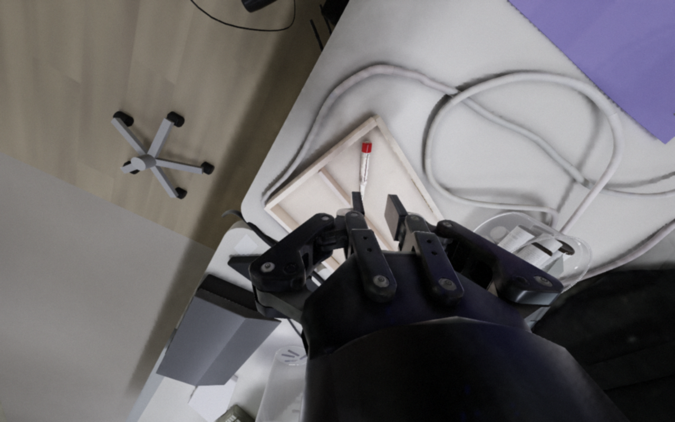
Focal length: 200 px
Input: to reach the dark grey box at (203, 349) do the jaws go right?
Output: Nope.
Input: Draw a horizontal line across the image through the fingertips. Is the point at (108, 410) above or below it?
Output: In the image, the point at (108, 410) is below the fingertips.
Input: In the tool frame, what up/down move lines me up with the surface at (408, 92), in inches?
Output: Move 3.3 inches up.
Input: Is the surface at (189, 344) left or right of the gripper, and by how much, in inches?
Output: Looks like 12.1 inches to the left.
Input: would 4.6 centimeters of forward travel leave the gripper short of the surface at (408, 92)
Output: Yep.
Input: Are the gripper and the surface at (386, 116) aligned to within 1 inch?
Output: Nope.
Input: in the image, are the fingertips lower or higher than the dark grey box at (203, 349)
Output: The fingertips are higher in the image.
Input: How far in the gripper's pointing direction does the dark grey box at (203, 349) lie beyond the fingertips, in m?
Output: About 0.051 meters, forward only.
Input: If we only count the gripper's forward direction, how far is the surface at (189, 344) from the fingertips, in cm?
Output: It's 5.2 centimeters.
